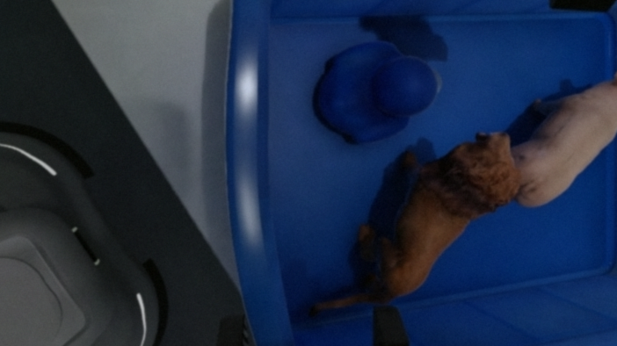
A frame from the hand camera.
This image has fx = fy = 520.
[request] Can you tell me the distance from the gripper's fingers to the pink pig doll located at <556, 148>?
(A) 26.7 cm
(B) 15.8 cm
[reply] B
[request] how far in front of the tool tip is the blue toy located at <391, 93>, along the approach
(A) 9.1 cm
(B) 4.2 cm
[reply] A
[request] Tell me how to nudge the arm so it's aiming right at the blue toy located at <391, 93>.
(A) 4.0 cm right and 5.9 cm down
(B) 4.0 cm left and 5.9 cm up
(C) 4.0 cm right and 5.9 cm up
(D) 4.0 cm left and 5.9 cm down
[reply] C
